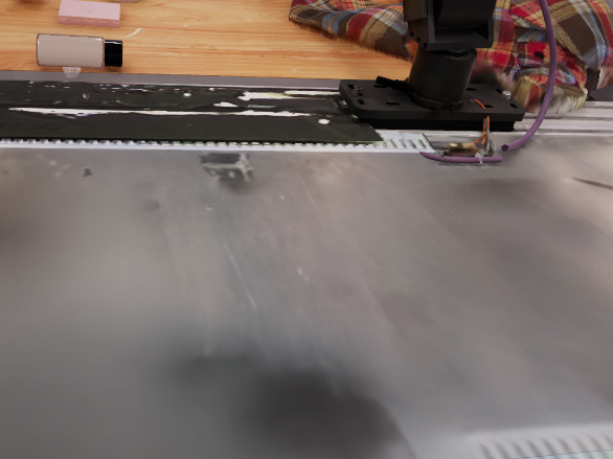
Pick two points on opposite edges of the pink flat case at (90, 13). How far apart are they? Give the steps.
True span ≈ 7.2 cm
Opposite edges: (58, 11), (119, 16)
Span in the image = √((119 − 58)² + (16 − 11)²) = 61 px
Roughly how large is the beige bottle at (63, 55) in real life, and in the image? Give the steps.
True span ≈ 7.1 cm
Opposite edges: (35, 54), (104, 58)
Span in the image = √((104 − 35)² + (58 − 54)²) = 69 px
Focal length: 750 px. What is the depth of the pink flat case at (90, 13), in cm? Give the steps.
Distance = focal length × true span ÷ span in the image = 750 × 7.2 ÷ 61 = 88.5 cm
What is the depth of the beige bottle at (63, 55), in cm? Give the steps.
Distance = focal length × true span ÷ span in the image = 750 × 7.1 ÷ 69 = 77.2 cm
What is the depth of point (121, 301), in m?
0.53
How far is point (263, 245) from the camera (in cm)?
60.7
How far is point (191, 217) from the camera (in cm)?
62.4
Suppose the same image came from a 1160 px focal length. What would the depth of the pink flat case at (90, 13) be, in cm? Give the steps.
Distance = focal length × true span ÷ span in the image = 1160 × 7.2 ÷ 61 = 136.9 cm
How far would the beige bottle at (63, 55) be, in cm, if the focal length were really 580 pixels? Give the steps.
Distance = focal length × true span ÷ span in the image = 580 × 7.1 ÷ 69 = 59.7 cm
